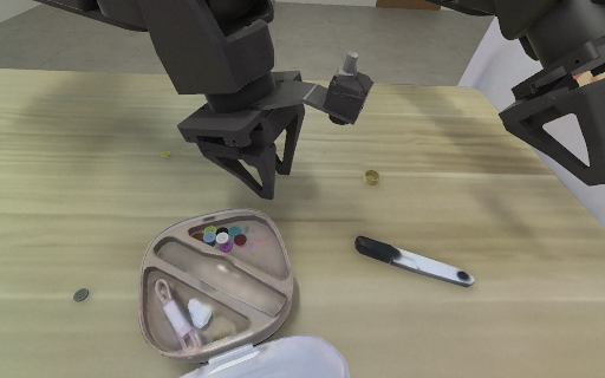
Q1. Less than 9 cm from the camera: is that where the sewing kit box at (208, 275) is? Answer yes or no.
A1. No

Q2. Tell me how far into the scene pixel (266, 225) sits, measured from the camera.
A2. Around 25.6 cm

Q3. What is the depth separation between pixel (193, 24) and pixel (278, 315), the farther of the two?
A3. Around 4.3 cm

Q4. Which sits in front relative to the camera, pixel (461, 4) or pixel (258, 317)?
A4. Pixel (258, 317)

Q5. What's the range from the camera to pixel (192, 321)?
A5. Around 19.6 cm

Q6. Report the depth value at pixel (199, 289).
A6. Around 20.4 cm

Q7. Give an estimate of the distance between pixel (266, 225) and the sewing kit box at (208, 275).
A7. Around 6.7 cm

